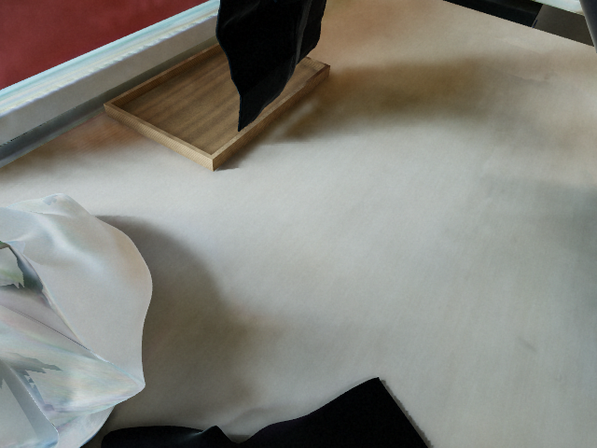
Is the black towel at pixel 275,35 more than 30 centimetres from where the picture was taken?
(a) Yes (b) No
a
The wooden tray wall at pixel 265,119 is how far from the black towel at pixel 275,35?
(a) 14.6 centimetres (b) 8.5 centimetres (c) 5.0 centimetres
a
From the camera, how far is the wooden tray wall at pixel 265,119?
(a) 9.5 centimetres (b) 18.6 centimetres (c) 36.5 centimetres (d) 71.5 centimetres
d
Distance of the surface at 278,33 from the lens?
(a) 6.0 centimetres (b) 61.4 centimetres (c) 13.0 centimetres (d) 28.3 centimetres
b
